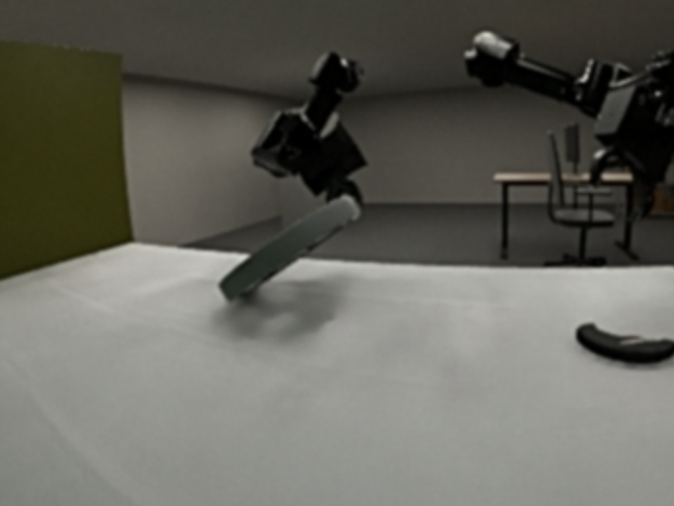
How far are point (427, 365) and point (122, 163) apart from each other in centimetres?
129.4

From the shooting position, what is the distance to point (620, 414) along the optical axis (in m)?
0.27

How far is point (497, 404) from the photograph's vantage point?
1.130 ft

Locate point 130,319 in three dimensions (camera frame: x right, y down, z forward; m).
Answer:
(-0.381, 0.133, 0.601)

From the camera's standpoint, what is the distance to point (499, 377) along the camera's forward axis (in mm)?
391

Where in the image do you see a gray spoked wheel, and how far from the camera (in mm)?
(238, 281), 543 mm

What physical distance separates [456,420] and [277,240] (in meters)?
0.34

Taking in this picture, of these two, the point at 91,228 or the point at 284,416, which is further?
the point at 91,228

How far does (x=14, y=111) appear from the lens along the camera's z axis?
0.76 metres

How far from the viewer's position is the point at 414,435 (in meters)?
0.32

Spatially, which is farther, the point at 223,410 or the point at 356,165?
the point at 356,165

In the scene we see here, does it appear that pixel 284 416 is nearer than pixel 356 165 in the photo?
Yes

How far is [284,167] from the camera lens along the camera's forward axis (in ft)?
2.52

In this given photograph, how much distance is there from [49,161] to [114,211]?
33.1 cm

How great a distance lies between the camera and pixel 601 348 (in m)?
0.37

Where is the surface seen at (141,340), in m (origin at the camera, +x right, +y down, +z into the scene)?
(-0.311, 0.149, 0.524)

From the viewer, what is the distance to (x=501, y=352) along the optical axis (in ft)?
1.45

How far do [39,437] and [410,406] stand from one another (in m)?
0.41
